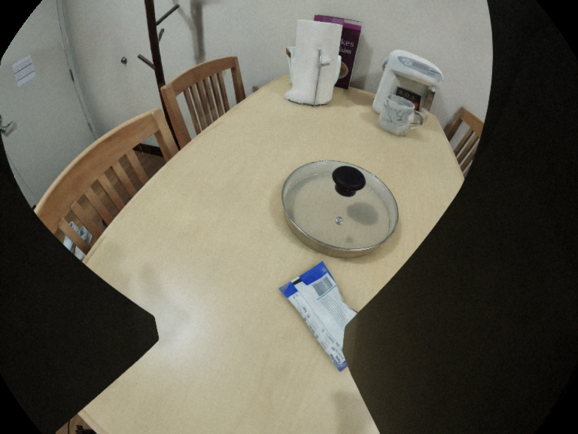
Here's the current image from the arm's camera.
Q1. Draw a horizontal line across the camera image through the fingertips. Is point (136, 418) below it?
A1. yes

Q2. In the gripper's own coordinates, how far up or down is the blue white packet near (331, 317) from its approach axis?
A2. down: 0.082m

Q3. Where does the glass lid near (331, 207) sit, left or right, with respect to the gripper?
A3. right

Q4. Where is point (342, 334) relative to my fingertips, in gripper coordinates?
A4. right: 0.081m, then down: 0.100m, then forward: 0.167m

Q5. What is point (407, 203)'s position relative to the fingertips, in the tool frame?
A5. right: 0.262m, then up: 0.064m, then forward: 0.351m

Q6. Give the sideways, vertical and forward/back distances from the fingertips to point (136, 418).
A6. left: 0.177m, then down: 0.213m, then forward: 0.078m

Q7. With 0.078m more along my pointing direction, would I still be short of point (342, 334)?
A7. yes

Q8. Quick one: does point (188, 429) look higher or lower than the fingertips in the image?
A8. lower

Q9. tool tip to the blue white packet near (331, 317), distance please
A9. around 0.208m

